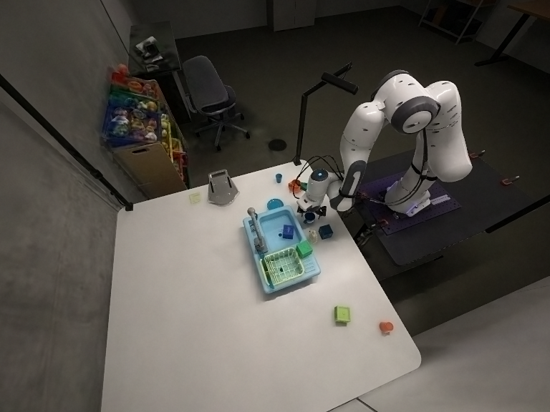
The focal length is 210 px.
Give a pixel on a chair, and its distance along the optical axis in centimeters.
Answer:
[214,92], 211.1 centimeters

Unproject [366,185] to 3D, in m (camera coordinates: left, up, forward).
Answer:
(-0.504, 0.113, 1.161)

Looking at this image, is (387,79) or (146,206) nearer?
(387,79)

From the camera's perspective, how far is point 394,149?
241.9 cm

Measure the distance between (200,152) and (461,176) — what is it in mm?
2348

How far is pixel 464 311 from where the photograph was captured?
150.8 cm

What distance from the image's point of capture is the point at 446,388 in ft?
1.968

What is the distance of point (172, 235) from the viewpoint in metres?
1.153

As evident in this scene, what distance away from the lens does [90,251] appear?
3.112 ft

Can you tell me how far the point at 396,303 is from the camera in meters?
1.544

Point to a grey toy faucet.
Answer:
[262, 244]

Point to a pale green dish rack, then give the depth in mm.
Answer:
(288, 279), 912 mm

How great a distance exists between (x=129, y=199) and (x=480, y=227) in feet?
6.757

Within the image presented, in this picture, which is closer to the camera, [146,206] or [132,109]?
[146,206]

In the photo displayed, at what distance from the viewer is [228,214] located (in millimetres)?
1222

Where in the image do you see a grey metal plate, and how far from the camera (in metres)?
(218, 189), 1.295 metres

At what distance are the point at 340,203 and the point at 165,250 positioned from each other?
91.1cm

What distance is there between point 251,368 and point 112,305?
0.693 m

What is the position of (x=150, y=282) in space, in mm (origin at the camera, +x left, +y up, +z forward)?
(606, -370, 1020)

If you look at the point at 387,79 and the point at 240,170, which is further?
the point at 240,170

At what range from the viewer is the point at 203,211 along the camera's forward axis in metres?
1.236
